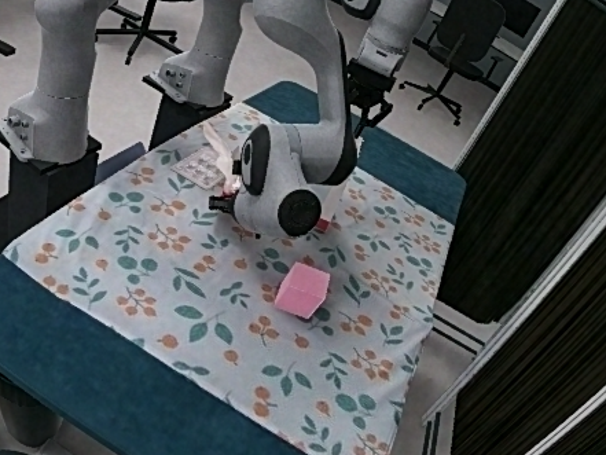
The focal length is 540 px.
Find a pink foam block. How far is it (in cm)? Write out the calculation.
Location: (313, 285)
Endpoints: (294, 314), (311, 267)
Span in the image = sqrt((311 - 294)**2 + (314 - 267)**2) = 50 px
Actual span ~ 8.9 cm
Depth = focal length * actual span / span in the image = 540 * 8.9 / 50 = 96.1 cm
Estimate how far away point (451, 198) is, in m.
1.576
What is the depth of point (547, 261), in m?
1.922
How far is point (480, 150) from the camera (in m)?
1.764
